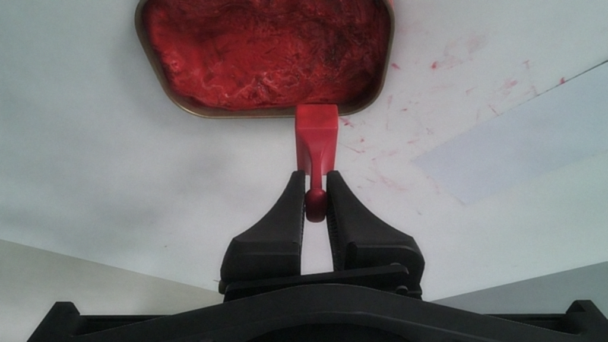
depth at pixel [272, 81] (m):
0.20
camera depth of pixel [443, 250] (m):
0.43
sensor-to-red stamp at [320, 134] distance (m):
0.15
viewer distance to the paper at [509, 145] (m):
0.26
